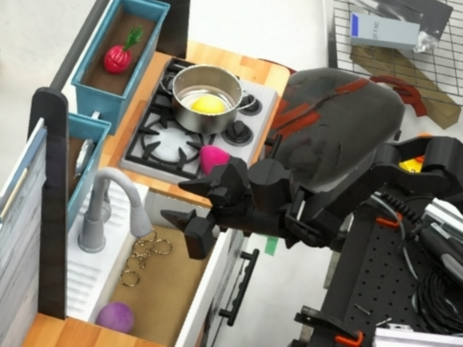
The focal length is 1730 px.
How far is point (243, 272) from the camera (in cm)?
371.3
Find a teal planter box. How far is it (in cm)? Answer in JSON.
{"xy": [116, 113], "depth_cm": 304.6}
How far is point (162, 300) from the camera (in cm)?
302.7
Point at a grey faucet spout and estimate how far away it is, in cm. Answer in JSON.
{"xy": [95, 203], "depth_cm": 288.6}
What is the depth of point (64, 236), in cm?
271.0
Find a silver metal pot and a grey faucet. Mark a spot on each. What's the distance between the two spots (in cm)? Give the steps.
Silver metal pot: at (185, 93), depth ≈ 320.8 cm
Grey faucet: at (86, 243), depth ≈ 295.3 cm
Difference in the image plane ≈ 30.6 cm
Depth difference = 320.8 - 295.3 = 25.5 cm
Straight-line distance = √(difference in the image plane² + depth difference²) = √(30.6² + 25.5²) = 39.8 cm
